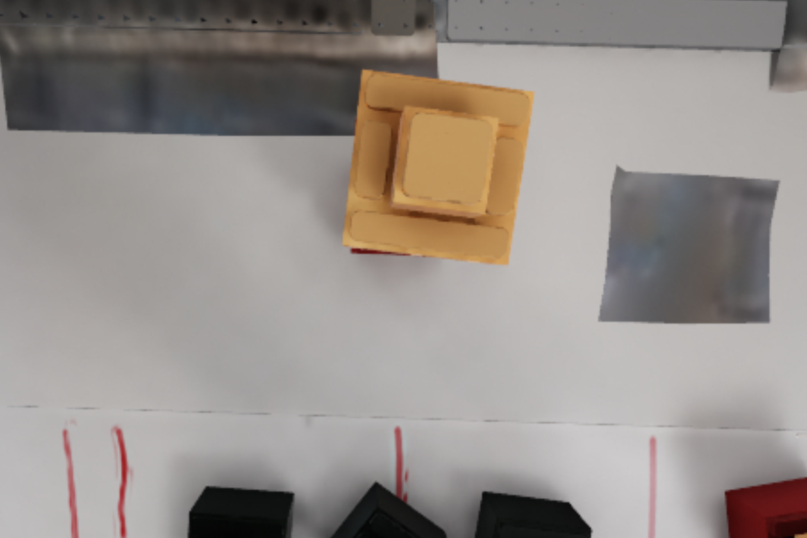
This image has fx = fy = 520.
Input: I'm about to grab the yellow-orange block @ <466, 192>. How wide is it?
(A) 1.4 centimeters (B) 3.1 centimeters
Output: (B) 3.1 centimeters
